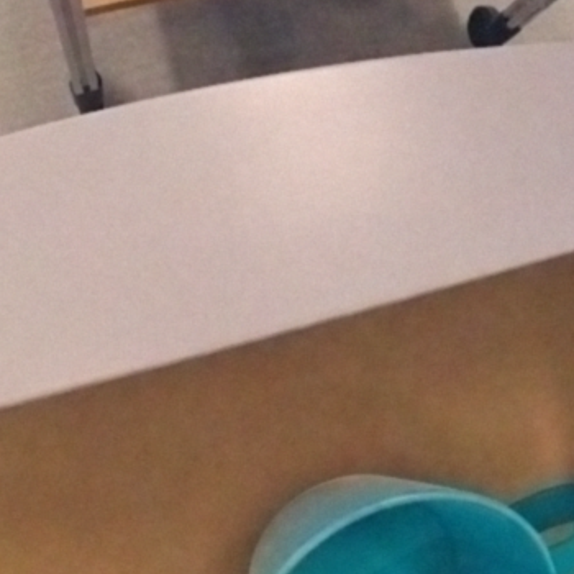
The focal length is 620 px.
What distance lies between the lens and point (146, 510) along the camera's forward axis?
124 millimetres

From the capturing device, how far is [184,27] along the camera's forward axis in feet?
1.890

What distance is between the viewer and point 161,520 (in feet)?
0.408

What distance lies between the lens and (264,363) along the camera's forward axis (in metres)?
0.133

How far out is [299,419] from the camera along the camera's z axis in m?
0.134

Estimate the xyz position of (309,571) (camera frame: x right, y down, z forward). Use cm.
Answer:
(0.5, 6.2, 12.7)

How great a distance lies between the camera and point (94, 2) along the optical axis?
38.8 cm

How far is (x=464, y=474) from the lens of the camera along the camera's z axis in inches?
5.60

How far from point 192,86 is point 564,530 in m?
0.525

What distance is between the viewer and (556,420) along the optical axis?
0.145m

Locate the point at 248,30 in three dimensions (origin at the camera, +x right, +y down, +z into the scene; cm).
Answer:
(-3.7, -25.7, 58.9)

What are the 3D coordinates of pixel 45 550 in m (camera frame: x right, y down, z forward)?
(-0.052, 0.056, 0.118)

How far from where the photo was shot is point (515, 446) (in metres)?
0.144
